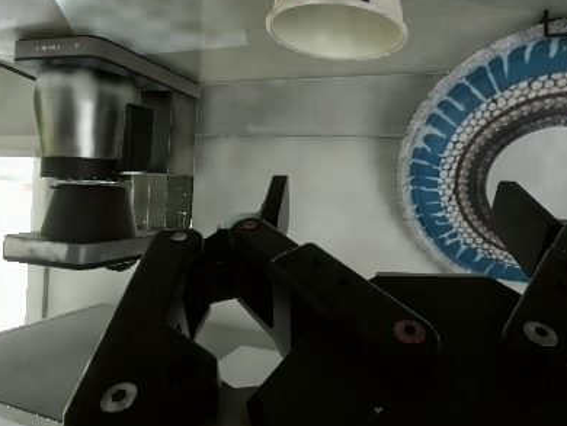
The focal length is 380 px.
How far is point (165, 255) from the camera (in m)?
0.096
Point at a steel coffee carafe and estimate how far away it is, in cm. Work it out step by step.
Position in the image: (87, 134)
Opposite edges: (93, 68), (93, 182)
Apparent size = 182 − 68 = 114 px
Physical size ≈ 17.8 cm
Depth = focal length × physical size / apparent size = 380 × 17.8 / 114 = 59.3 cm
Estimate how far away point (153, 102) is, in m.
0.704
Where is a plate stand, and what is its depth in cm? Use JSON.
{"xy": [544, 16], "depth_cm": 41.2}
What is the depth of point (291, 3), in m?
0.201
